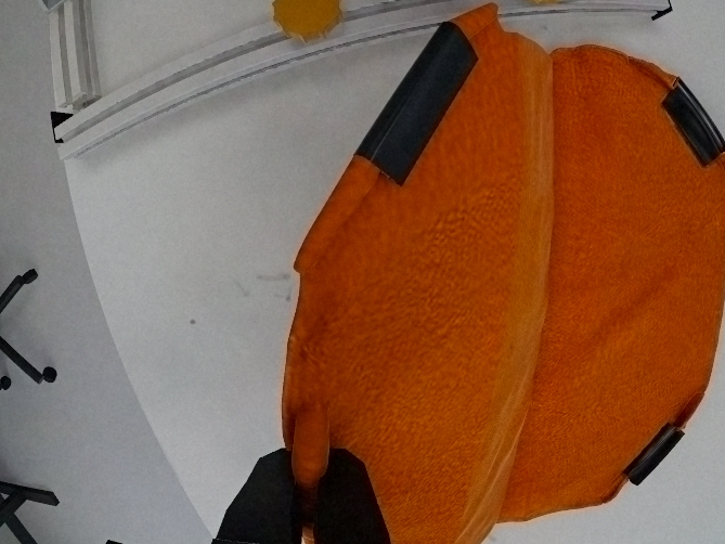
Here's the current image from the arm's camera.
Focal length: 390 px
How much more distant from the viewpoint is the orange cloth at (539, 358) than the spot at pixel (160, 70)? Measure in millimeters.
Answer: I'd say 40 millimeters.
I'm trying to figure out if the spot at pixel (222, 233) or the spot at pixel (654, 541) is closer to the camera. Which?
Answer: It's the spot at pixel (222, 233).
I'm checking: the spot at pixel (288, 221) further than 400 millimeters from the camera?
Answer: no
Which lies at a shorter distance from the camera: the spot at pixel (145, 373) or the spot at pixel (92, 321)?
Answer: That's the spot at pixel (145, 373).
Estimate depth: the spot at pixel (514, 517). Measure in millimeters.
Answer: Its depth is about 225 millimeters.
